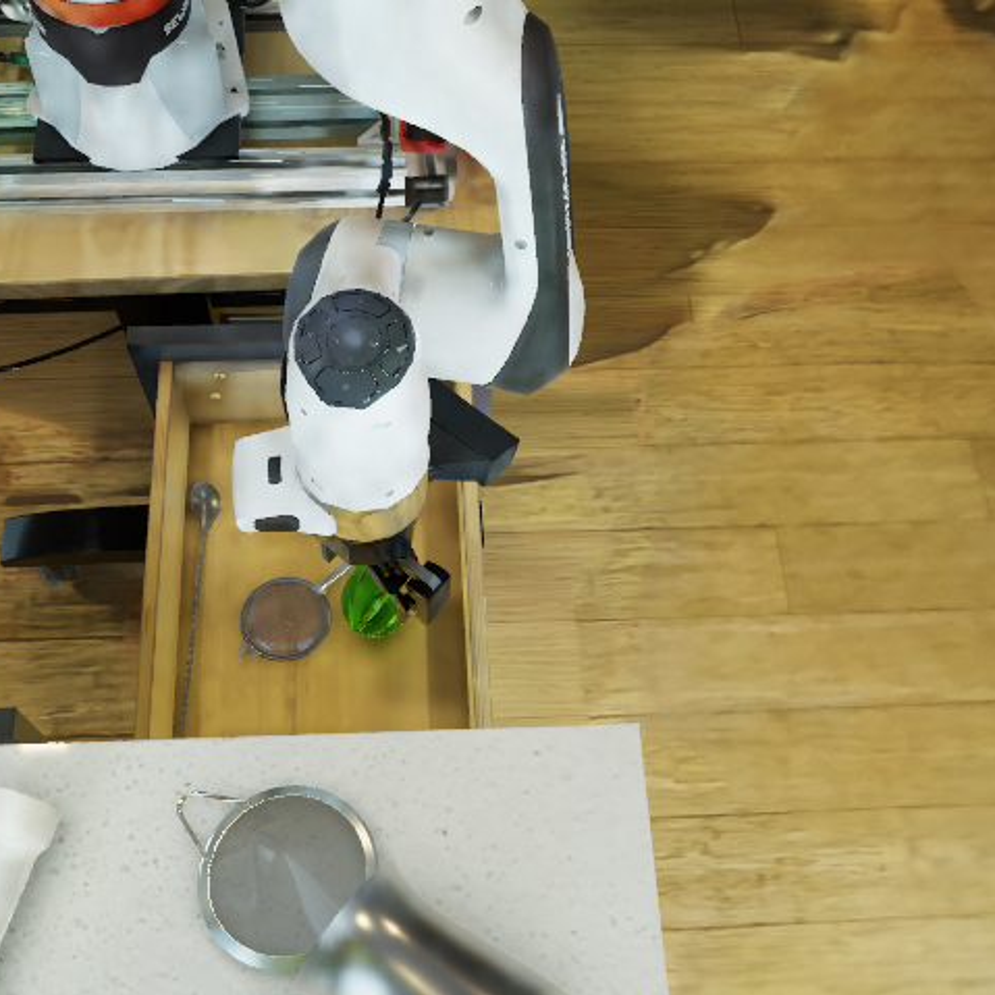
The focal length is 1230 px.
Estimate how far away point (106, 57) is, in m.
0.925
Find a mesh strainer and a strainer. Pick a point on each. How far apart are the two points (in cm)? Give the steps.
Mesh strainer: pixel (248, 900), depth ≈ 61.7 cm
Strainer: pixel (291, 634), depth ≈ 102.3 cm
Gap in the image plane ≈ 9.6 cm
Depth gap = 102.3 − 61.7 = 40.6 cm
Straight-line distance = √(gap in the image plane² + depth gap²) = √(9.6² + 40.6²) = 41.7 cm
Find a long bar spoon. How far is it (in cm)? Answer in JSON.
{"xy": [202, 497], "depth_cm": 108.5}
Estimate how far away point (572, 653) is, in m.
1.680
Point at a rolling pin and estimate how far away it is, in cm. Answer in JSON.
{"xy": [28, 825], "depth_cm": 62.5}
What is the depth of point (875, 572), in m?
1.753
